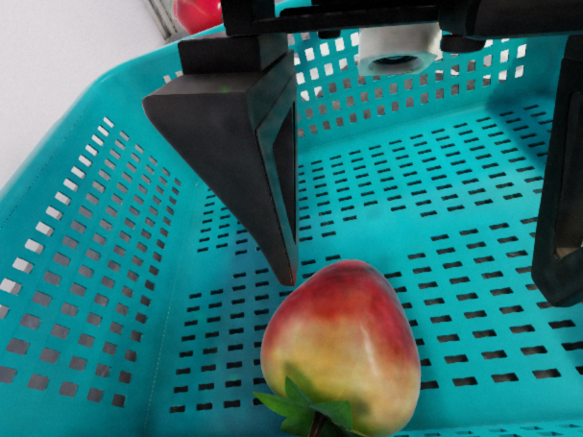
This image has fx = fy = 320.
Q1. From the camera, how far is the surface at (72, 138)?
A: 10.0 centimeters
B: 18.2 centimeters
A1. B: 18.2 centimeters

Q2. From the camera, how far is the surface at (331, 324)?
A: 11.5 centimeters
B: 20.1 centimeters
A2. A: 11.5 centimeters

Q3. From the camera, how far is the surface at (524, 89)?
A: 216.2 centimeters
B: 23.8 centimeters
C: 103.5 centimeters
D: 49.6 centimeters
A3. B: 23.8 centimeters

